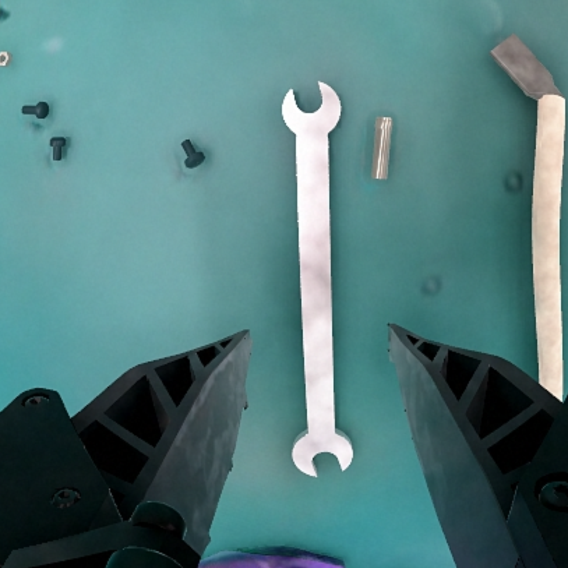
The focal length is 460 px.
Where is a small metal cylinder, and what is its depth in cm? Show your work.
Location: (380, 130)
Opposite edges: (379, 178), (384, 117)
Apparent size = √((384 − 379)² + (178 − 117)²) = 61 px
Physical size ≈ 1.8 cm
Depth = focal length × physical size / apparent size = 460 × 1.8 / 61 = 13.6 cm
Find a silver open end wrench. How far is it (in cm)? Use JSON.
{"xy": [320, 391], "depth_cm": 15.2}
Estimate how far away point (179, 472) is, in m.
0.060
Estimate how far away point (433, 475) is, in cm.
7.4
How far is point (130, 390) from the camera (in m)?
0.073
